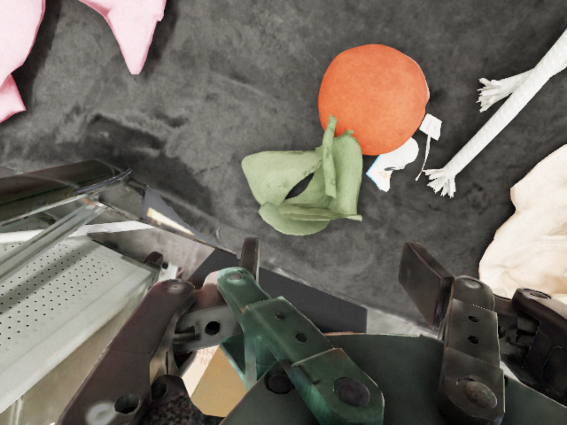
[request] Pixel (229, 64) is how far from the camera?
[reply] 30.8 cm
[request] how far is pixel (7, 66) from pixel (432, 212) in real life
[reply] 41.1 cm
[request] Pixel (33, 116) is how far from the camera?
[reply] 35.5 cm
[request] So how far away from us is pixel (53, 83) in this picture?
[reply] 34.7 cm
